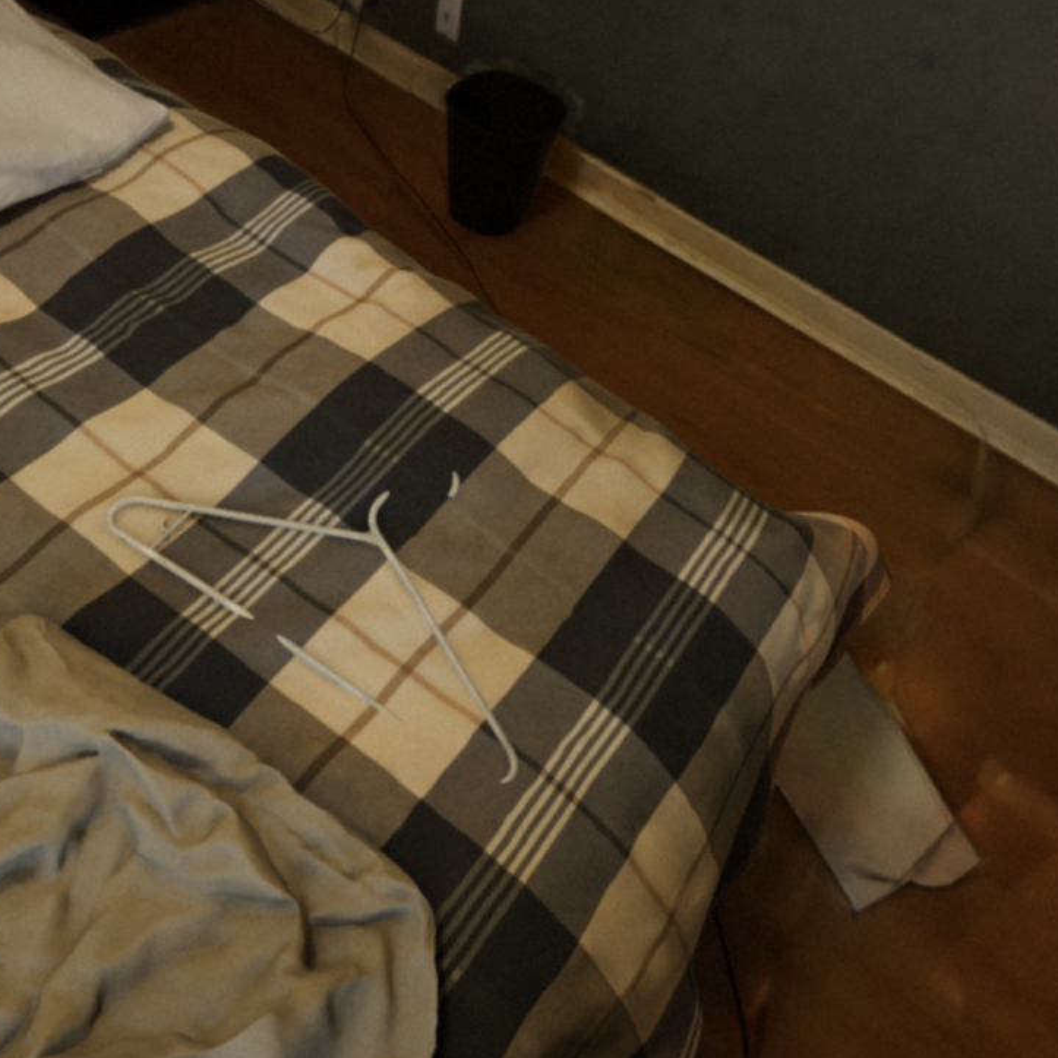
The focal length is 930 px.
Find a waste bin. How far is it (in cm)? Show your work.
Position in the image: (490, 136)
Edges: (457, 222), (518, 74)
Span in the image = sqrt((518 - 457)^2 + (222 - 74)^2) = 160 px
Physical span: about 33.6 cm
Distance from the camera = focal length * physical span / span in the image = 930 * 33.6 / 160 = 195.3 cm
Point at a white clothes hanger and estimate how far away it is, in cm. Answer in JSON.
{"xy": [409, 584], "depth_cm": 81.8}
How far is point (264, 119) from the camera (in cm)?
224.8
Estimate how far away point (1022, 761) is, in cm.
151.2
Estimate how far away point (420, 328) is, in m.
0.994
